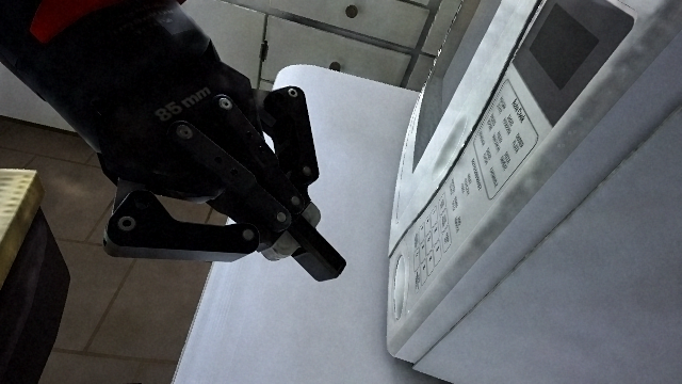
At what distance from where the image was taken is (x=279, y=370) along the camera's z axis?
11.26 inches

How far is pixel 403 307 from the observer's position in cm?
28.7

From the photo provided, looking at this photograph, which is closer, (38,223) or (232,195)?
(232,195)

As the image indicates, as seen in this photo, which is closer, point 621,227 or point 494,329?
point 621,227

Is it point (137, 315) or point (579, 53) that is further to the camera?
point (137, 315)

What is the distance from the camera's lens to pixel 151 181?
0.492ft

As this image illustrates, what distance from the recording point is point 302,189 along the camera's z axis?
0.192m

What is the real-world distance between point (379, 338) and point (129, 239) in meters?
0.254

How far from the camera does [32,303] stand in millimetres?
385

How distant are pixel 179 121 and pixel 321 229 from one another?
26.2 cm

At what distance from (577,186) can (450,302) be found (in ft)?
0.366

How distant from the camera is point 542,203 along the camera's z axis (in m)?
0.172

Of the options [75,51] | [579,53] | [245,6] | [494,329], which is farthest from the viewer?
[245,6]

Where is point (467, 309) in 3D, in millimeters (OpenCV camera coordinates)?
(84, 78, 237)

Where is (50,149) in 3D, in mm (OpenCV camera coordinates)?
(-1084, -157, 1335)

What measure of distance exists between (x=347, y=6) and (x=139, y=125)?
3.066 ft

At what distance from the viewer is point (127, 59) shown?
0.134 meters

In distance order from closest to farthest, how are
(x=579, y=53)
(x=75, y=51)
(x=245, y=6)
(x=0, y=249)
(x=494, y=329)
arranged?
(x=75, y=51) < (x=579, y=53) < (x=494, y=329) < (x=0, y=249) < (x=245, y=6)

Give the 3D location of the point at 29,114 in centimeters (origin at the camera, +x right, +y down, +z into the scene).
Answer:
(-110.1, -27.3, 126.3)

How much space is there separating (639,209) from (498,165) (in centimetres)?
6.4

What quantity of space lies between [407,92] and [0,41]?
65.6cm

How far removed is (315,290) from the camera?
1.134ft

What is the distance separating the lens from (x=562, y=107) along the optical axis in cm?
15.7
